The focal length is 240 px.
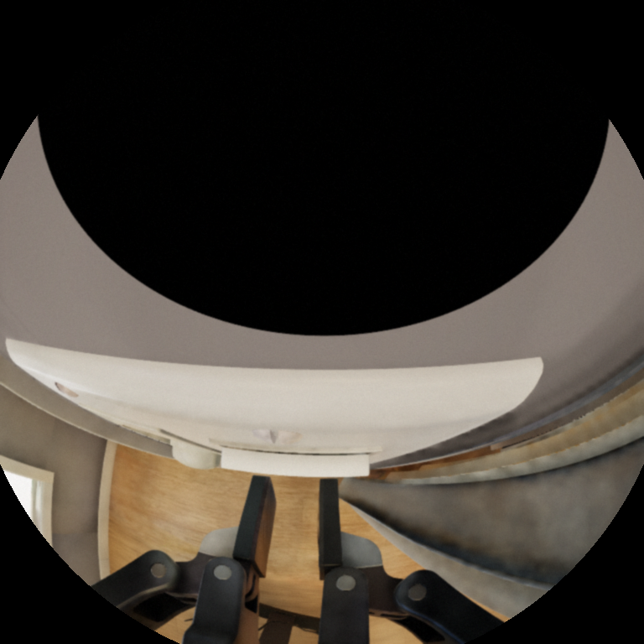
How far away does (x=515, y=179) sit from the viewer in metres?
0.081

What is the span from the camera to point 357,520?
867 mm

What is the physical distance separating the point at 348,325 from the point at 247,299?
0.078 metres

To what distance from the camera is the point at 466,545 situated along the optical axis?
0.087 metres

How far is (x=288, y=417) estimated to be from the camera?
2.3 centimetres

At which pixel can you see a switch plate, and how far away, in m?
(309,402), 0.022 m

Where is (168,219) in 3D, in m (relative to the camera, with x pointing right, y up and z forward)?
(-0.085, 0.056, 0.106)

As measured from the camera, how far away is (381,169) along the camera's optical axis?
0.297 ft

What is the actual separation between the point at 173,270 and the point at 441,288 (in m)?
0.181

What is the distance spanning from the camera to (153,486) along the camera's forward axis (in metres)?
0.882

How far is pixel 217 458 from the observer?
7.7 cm

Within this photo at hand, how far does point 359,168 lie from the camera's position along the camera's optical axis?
0.091 m

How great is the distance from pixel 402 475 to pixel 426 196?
100.3 centimetres

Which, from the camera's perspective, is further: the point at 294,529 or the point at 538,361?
the point at 294,529

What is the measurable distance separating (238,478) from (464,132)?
4.384 feet

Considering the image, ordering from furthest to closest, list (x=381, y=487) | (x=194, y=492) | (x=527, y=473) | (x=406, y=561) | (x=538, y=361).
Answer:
(x=194, y=492)
(x=406, y=561)
(x=381, y=487)
(x=527, y=473)
(x=538, y=361)

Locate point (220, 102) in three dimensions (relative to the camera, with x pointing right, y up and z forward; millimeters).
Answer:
(-41, 88, 63)
